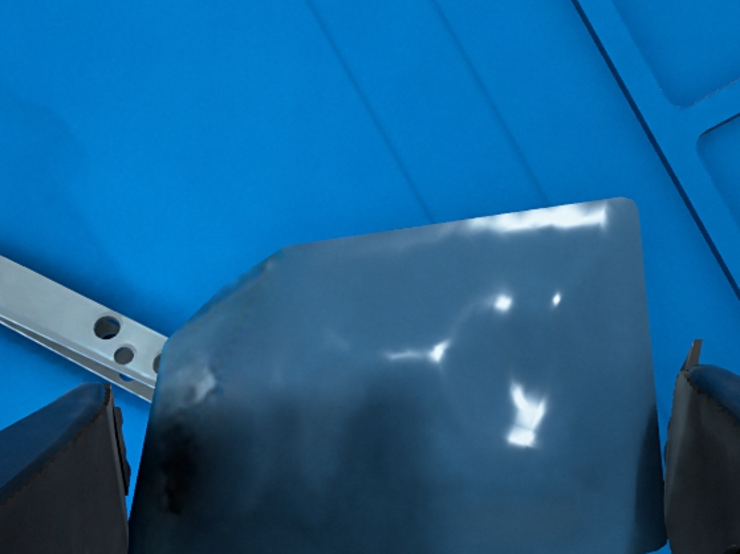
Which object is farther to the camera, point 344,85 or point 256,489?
point 344,85

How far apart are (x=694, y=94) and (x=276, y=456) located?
108mm

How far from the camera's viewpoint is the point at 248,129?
17.6 centimetres

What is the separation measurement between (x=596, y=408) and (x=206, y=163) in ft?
0.308

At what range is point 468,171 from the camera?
174 mm

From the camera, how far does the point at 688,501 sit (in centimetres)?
9.2

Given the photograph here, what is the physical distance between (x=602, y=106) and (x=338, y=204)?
47 millimetres

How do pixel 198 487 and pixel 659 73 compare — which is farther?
pixel 659 73

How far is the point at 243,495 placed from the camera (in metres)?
0.101

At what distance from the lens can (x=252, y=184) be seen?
17.5 centimetres

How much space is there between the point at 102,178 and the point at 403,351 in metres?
0.092

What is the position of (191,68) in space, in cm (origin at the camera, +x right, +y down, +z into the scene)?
(-3.0, -3.5, 17.7)

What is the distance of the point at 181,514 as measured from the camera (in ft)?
0.338

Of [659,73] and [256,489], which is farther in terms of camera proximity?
[659,73]

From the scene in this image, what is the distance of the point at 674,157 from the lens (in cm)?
17.2

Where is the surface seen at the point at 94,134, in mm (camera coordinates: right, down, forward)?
(-46, -24, 177)

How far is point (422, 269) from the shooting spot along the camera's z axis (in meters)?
0.105
